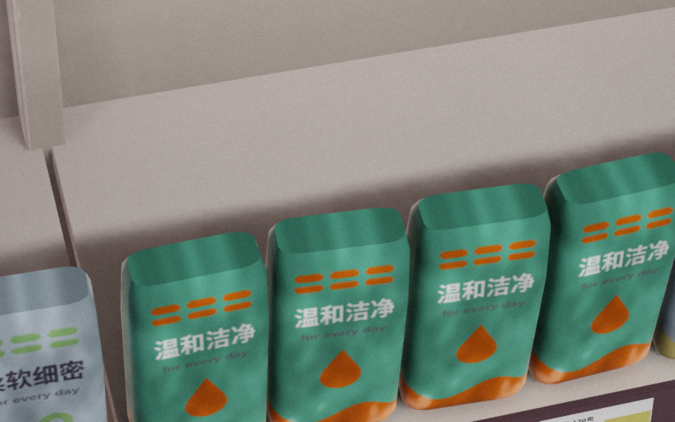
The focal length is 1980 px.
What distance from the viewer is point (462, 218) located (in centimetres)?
128.7

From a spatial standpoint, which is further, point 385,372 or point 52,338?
point 385,372

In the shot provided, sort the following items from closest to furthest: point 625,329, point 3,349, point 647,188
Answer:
point 3,349 < point 647,188 < point 625,329

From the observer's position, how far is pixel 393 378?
1.367 metres

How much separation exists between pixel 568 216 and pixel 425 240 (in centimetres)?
9.8

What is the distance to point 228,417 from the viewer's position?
4.425ft

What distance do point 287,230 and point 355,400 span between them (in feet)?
0.530

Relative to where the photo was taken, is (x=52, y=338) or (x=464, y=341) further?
(x=464, y=341)

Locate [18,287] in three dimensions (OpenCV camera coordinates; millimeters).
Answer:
(-199, 48, 1235)

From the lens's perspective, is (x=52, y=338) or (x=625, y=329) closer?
(x=52, y=338)

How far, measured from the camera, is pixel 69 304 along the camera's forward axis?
1.229 m

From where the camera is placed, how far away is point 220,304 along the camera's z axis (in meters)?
1.259

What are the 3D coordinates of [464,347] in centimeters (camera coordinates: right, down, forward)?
(8.7, 9.4, 136.1)

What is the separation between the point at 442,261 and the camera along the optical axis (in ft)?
4.231

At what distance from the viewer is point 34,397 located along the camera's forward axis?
4.162ft

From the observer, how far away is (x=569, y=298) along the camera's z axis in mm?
1353

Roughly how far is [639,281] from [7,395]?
1.425 ft

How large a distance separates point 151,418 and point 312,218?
0.584 ft

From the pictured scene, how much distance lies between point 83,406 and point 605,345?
14.83 inches

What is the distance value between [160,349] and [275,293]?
0.082m

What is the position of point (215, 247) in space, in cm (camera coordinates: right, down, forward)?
(-7.8, 2.3, 126.3)

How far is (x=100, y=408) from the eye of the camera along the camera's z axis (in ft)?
4.273

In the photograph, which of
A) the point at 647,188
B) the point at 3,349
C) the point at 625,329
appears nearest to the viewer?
the point at 3,349
